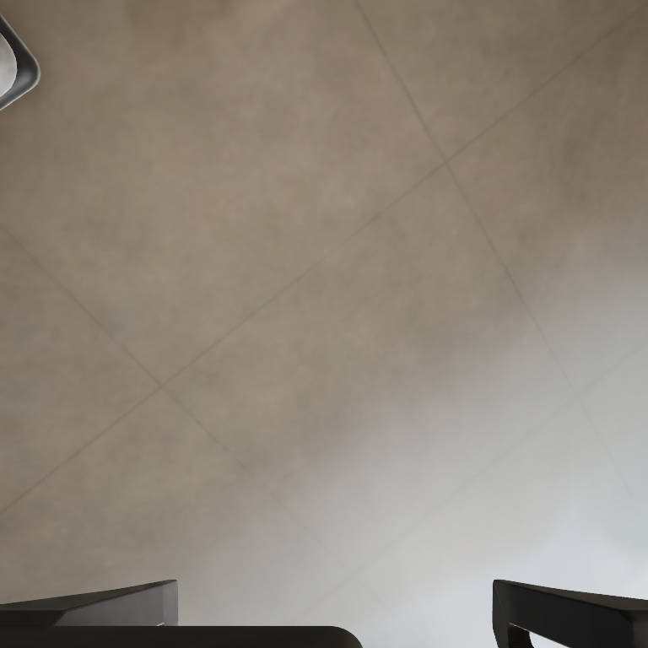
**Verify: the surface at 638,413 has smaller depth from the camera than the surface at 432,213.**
No

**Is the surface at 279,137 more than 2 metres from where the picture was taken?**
No

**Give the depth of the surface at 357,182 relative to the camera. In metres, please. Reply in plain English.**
I'd estimate 1.017 metres.

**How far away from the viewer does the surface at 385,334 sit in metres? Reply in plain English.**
The surface at 385,334 sits about 1.132 metres away.

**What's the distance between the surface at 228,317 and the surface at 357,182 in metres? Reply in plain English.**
roughly 0.306 metres

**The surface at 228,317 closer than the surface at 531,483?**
Yes

